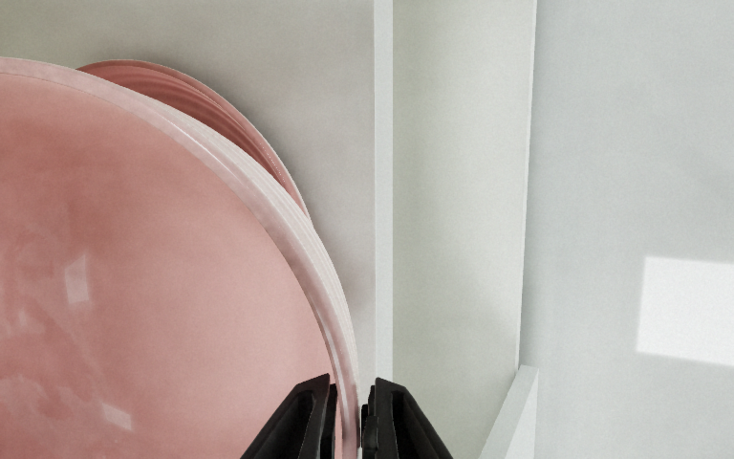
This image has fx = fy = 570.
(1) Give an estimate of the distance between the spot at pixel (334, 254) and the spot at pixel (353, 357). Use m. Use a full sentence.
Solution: Measured point to point, the spot at pixel (334, 254) and the spot at pixel (353, 357) are 0.099 meters apart.
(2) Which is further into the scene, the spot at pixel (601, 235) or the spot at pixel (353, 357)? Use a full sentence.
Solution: Ranking the spot at pixel (601, 235) and the spot at pixel (353, 357) by depth, the farther comes out as the spot at pixel (601, 235).
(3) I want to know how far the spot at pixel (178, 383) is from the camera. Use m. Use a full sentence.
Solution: The z-distance from the camera to the spot at pixel (178, 383) is 0.196 meters.
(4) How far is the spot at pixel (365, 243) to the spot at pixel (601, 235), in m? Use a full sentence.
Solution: distance from the spot at pixel (365, 243) to the spot at pixel (601, 235) is roughly 0.436 meters
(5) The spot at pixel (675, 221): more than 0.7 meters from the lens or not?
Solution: No.
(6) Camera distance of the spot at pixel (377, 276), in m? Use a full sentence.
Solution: The image puts the spot at pixel (377, 276) at a depth of 0.213 meters.
